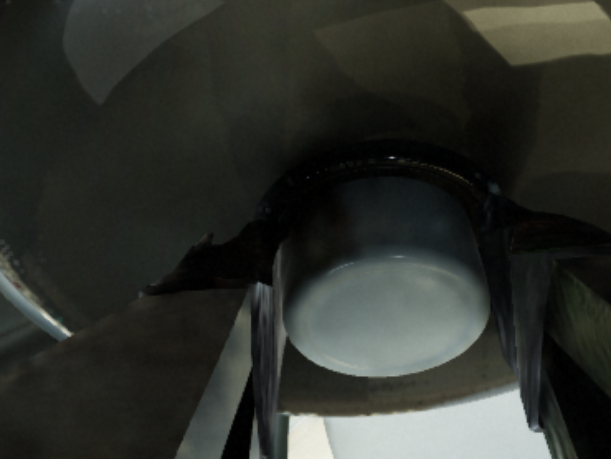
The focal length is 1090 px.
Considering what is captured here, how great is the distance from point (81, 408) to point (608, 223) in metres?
0.089

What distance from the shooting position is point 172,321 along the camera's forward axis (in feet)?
0.353

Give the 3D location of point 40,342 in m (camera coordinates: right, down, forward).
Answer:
(-0.087, 0.037, 0.366)

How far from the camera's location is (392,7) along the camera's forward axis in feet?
0.398

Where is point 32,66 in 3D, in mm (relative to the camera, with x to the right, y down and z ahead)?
(-33, -20, 130)

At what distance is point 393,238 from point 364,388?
5.7cm

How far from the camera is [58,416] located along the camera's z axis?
0.279ft

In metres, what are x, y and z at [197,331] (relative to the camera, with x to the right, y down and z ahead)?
(-0.010, 0.010, 0.104)

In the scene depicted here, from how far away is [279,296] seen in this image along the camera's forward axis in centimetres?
13.9

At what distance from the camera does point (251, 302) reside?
118 mm

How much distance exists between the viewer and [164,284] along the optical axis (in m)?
0.117

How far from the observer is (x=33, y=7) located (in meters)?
0.126

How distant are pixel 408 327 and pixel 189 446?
60 mm

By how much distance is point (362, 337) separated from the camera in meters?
0.141

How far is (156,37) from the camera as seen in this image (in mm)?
125

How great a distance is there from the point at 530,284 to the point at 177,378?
4.8 centimetres
